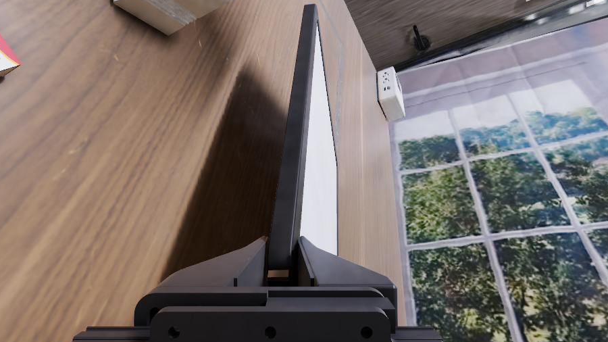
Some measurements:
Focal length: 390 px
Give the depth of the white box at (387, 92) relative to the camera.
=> It's about 36.2 in away.
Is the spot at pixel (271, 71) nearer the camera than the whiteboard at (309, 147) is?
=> No
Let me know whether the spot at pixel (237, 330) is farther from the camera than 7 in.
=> No
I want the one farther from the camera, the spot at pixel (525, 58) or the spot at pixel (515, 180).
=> I'd go with the spot at pixel (525, 58).
